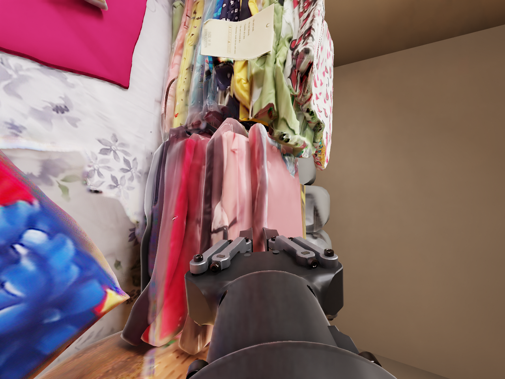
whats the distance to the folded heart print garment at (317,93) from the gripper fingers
32.0 centimetres, roughly.
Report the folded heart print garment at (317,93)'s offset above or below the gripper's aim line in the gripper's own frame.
The gripper should go 22.2 centimetres up.
